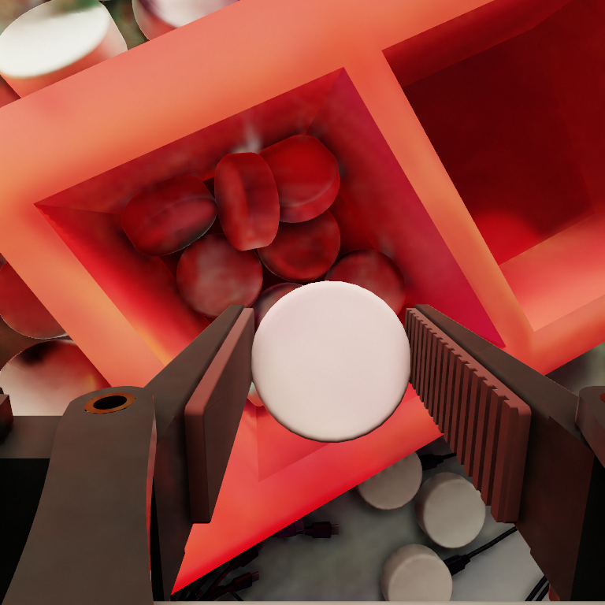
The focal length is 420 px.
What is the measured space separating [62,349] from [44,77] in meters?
0.119

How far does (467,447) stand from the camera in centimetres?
8.2

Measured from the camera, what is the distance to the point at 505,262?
27.2 cm

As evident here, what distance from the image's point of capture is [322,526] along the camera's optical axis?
29.2cm

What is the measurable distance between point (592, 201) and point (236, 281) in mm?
243

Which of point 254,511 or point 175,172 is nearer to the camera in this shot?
point 254,511

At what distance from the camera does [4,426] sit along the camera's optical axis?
0.054 m

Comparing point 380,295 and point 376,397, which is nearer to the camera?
point 376,397

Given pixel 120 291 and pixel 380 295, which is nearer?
pixel 120 291

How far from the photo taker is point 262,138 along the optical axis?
0.207 meters

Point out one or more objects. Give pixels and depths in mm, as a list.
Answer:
- disc (187,214): 214 mm

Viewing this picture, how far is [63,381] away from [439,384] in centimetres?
18.0

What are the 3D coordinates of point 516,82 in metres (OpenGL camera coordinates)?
(0.127, 0.131, -0.247)

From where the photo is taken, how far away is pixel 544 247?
267mm

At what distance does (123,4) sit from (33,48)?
51 mm

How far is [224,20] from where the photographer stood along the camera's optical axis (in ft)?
0.476

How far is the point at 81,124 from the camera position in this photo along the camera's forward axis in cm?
14.6

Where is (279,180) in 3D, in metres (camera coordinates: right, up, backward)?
(-0.013, 0.065, -0.224)
